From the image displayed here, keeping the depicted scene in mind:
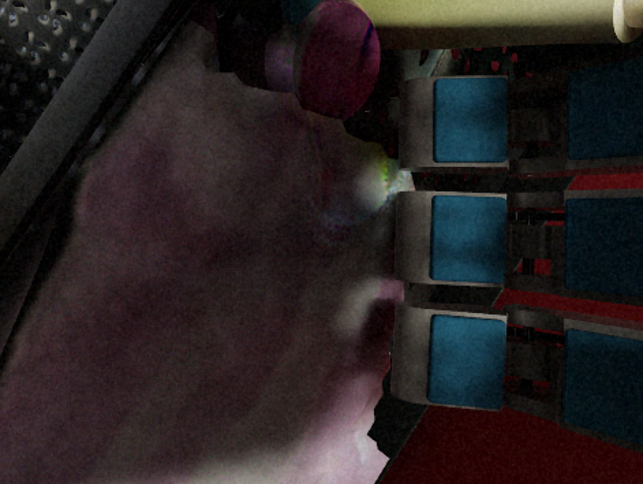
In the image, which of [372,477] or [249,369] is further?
[372,477]

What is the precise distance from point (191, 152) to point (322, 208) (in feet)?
0.118

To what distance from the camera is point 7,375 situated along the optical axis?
93 mm

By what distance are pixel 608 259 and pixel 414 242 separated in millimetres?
43

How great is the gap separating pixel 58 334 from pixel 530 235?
11.7 cm

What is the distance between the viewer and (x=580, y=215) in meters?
0.118

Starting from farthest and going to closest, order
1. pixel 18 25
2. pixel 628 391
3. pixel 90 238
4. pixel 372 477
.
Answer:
1. pixel 18 25
2. pixel 372 477
3. pixel 628 391
4. pixel 90 238

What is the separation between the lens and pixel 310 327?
12.7cm

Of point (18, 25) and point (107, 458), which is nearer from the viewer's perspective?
point (107, 458)

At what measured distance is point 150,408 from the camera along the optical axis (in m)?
0.107

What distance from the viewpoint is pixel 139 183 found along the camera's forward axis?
0.306ft

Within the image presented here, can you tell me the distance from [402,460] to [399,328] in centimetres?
14.1

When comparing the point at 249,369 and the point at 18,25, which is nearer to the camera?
the point at 249,369

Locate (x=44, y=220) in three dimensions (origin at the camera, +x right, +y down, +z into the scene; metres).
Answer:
(-0.061, -0.005, 0.098)

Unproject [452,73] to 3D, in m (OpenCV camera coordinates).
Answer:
(0.055, -0.072, 0.200)

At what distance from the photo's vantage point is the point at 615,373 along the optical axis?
114 mm

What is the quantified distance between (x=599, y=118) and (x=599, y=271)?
0.117ft

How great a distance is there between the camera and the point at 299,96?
114mm

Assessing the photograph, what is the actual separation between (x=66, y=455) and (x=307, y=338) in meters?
0.062

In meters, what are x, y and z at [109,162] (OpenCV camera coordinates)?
(-0.043, -0.016, 0.091)

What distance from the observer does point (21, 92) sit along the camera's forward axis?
13.48 inches

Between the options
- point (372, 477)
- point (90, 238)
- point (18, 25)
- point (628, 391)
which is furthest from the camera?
point (18, 25)

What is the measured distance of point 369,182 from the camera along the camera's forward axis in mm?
128
